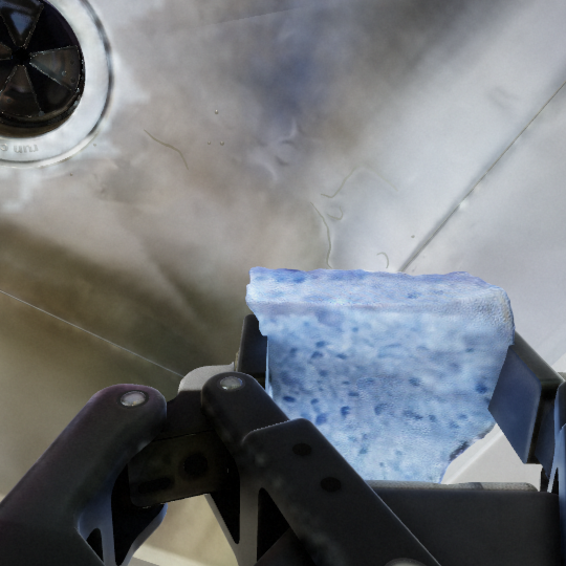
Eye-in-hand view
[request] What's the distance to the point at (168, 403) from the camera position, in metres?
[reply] 0.12 metres or so.
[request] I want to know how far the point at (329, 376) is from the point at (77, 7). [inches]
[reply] Approximately 11 inches.
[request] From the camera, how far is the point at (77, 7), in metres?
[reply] Close to 0.33 metres.
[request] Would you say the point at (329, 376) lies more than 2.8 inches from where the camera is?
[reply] yep
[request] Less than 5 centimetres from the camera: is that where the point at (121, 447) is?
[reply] nope
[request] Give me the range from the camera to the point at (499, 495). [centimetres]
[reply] Looks like 9 centimetres.
